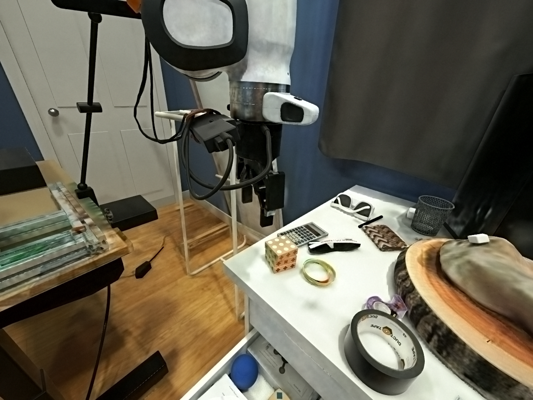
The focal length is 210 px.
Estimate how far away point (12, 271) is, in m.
0.42
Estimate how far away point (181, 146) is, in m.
0.26
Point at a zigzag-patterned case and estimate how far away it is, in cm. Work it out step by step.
Location: (392, 240)
Edge pixels: (369, 225), (397, 251)
Size in the image = √((397 - 369)² + (251 - 225)²) = 38 px
True size ≈ 10.9 cm
Distance = focal length · true size / size in the image = 210 · 10.9 / 38 = 60.2 cm
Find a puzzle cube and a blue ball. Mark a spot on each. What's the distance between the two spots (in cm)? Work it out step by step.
Puzzle cube: pixel (286, 251), depth ≈ 46.2 cm
Blue ball: pixel (248, 368), depth ≈ 46.9 cm
Gap across the image ≈ 27.8 cm
Depth gap = 46.9 - 46.2 = 0.7 cm
Distance = √(gap across the image² + depth gap²) = √(27.8² + 0.7²) = 27.8 cm
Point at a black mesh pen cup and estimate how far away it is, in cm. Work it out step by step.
Location: (418, 228)
Edge pixels: (427, 235), (438, 197)
Size in the image = √((438 - 427)² + (235 - 197)²) = 40 px
True size ≈ 12.5 cm
Distance = focal length · true size / size in the image = 210 · 12.5 / 40 = 65.6 cm
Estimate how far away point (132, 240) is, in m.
1.71
